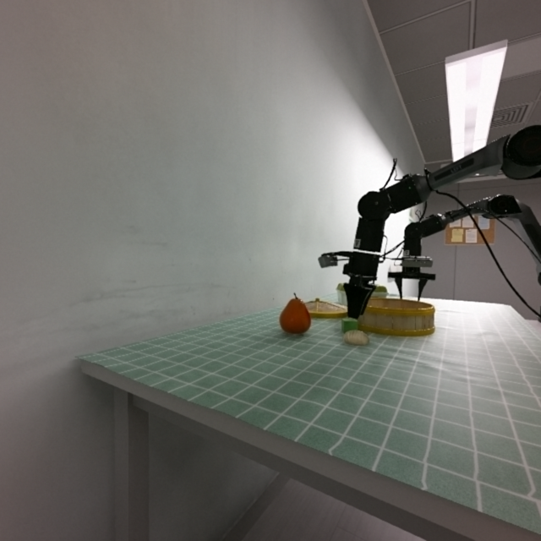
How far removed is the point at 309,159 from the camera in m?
1.361

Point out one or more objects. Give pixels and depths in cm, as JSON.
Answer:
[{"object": "orange red pear", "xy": [292, 314], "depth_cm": 71.1}, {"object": "bamboo steamer", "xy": [396, 323], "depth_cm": 72.9}]

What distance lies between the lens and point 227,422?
1.184ft

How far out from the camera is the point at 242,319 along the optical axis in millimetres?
890

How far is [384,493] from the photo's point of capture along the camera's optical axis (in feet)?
0.870

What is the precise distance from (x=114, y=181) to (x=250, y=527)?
118.8 cm

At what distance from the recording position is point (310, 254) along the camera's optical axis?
4.614 feet

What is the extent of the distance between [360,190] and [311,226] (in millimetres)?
839

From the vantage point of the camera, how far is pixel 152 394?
0.437 meters

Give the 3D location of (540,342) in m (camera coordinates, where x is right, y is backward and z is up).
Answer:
(0.628, -0.698, -0.168)

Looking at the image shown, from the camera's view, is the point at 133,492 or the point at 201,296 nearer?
the point at 133,492

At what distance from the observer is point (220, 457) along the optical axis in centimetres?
91.2

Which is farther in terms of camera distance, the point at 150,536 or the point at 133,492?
the point at 150,536

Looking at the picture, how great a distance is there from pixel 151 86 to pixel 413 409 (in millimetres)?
789

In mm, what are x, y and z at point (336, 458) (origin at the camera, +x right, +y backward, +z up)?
(63, -288, -181)

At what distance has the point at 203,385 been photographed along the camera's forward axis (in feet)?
1.426

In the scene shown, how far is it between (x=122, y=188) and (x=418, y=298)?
0.894m

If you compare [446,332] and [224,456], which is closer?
[446,332]
